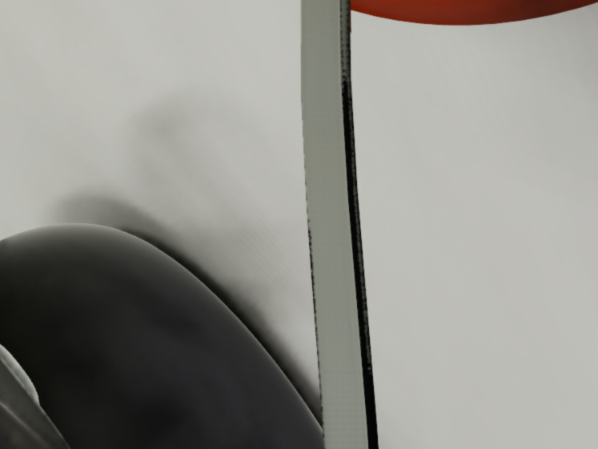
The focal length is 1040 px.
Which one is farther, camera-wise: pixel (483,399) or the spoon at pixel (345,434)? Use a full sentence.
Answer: Comparing the spoon at pixel (345,434) and pixel (483,399), the more distant object is pixel (483,399).
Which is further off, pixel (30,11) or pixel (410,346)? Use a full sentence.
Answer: Between pixel (30,11) and pixel (410,346), the greater distance from the camera belongs to pixel (30,11).
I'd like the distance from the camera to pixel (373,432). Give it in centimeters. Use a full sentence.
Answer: The depth at pixel (373,432) is 8 cm.
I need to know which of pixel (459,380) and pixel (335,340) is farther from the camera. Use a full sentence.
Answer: When pixel (459,380) and pixel (335,340) are compared by camera distance, the farther is pixel (459,380).
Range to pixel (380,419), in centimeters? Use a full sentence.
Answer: Pixel (380,419) is at a depth of 31 cm.
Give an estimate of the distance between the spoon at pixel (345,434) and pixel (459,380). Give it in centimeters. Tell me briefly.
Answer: Straight-line distance, the spoon at pixel (345,434) to pixel (459,380): 18 cm.
